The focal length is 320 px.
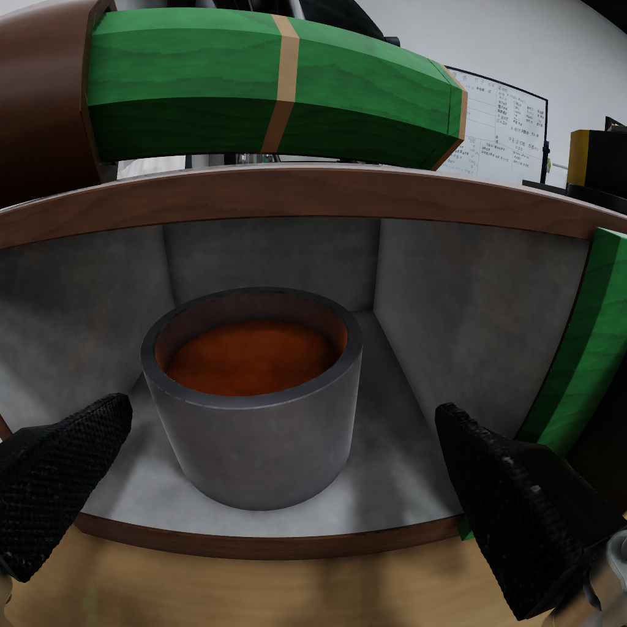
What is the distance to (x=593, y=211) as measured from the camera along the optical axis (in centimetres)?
3.8

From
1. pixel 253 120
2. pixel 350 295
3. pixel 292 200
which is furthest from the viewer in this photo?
pixel 350 295

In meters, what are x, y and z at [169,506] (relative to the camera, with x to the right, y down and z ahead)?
(-0.046, 0.062, 0.082)

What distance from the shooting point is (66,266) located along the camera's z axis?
0.09 m

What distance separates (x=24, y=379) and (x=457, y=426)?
0.11 meters

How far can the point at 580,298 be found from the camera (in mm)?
43

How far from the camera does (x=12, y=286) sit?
0.196 feet

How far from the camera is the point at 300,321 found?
0.12 m

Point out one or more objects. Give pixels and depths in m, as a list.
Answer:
- ring (301, 424): 0.071 m
- green octagonal cylinder (156, 71): 0.044 m

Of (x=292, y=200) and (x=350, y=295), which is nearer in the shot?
(x=292, y=200)

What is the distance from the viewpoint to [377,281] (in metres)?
0.19

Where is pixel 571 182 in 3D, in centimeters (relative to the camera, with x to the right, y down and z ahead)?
(9.3, -4.7, 8.2)

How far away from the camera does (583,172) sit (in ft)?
0.24

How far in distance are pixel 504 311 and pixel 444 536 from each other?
0.08 meters

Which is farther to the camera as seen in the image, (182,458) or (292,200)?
(182,458)

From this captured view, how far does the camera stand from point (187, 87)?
4.8 centimetres

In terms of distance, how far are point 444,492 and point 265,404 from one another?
2.79 inches

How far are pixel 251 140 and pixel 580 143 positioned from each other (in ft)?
0.35
